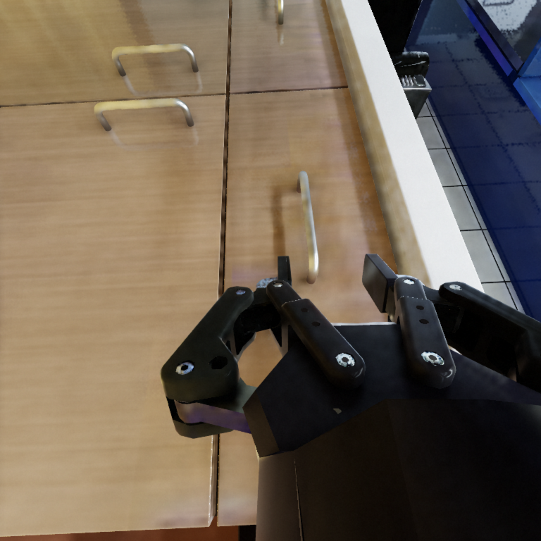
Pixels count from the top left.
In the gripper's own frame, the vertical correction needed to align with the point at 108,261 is 2.3 centimetres down.
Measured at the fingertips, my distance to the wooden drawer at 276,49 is 38.1 centimetres.
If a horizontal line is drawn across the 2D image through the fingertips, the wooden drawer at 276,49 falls above it.
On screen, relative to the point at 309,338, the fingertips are higher.
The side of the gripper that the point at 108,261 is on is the left.
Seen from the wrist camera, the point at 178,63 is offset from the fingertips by 17.3 centimetres left.
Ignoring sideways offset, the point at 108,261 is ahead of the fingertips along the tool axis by 6.3 centimetres.
